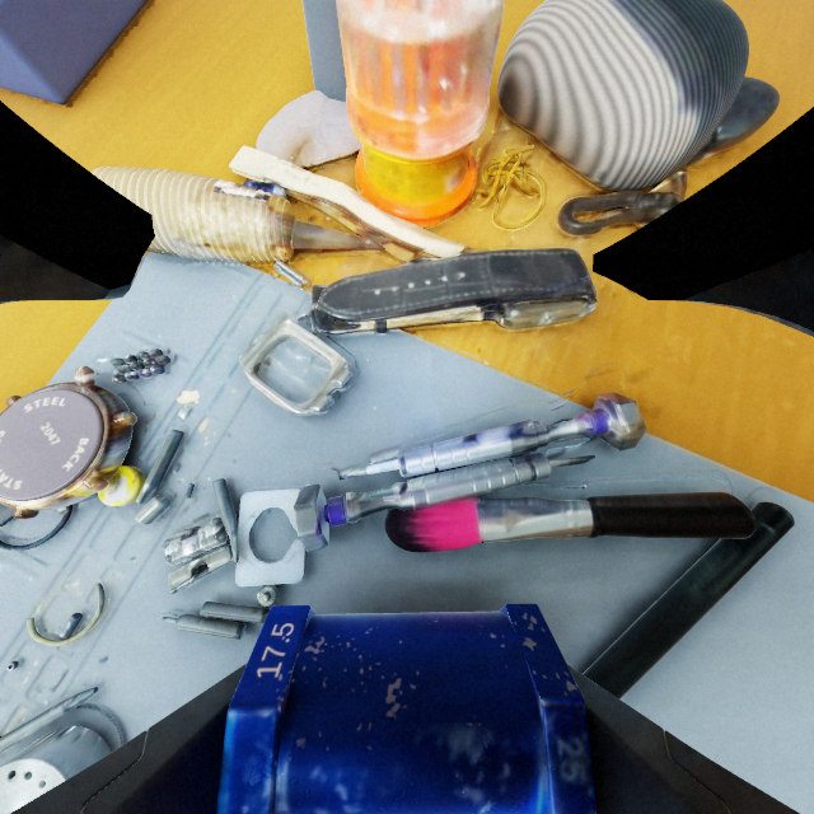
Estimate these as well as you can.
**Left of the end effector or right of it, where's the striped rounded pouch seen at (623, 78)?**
Right

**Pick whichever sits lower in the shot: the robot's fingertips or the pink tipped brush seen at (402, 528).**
The robot's fingertips

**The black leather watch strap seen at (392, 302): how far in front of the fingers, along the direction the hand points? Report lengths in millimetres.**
About 23 millimetres

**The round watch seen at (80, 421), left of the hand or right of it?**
Left

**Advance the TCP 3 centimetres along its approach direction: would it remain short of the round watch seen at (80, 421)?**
Nope

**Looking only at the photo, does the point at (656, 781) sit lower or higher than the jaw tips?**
Lower

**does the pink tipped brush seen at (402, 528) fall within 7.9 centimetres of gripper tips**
Yep

